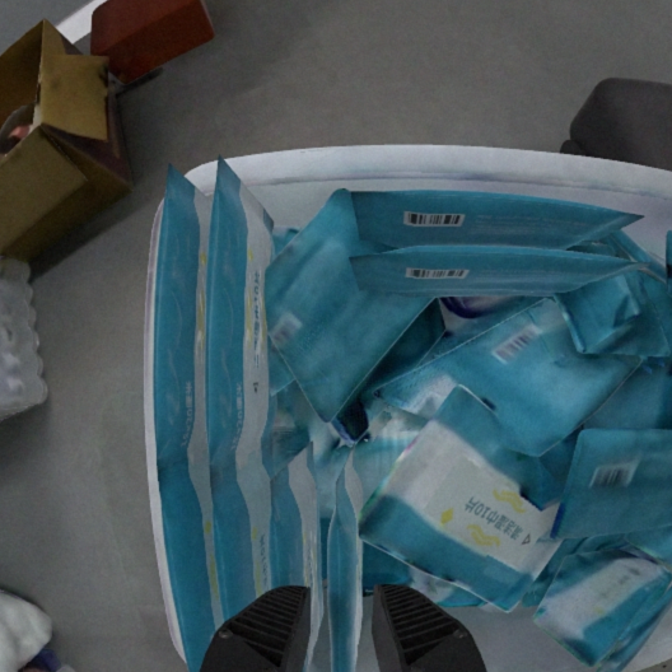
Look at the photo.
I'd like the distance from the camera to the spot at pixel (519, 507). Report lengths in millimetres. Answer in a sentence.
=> The camera sees the spot at pixel (519, 507) at a depth of 186 millimetres.
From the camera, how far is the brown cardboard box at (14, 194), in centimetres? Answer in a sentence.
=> The camera sees the brown cardboard box at (14, 194) at a depth of 57.7 centimetres.
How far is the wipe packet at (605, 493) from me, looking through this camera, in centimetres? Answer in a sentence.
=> Along the camera's viewing axis, the wipe packet at (605, 493) is 16.8 centimetres out.
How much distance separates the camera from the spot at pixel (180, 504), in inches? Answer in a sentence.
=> In camera coordinates, the spot at pixel (180, 504) has a depth of 6.1 inches.
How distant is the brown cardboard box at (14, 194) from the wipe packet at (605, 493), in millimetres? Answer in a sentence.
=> The actual distance between the wipe packet at (605, 493) and the brown cardboard box at (14, 194) is close to 931 millimetres.
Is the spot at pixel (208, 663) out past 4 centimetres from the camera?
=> Yes.
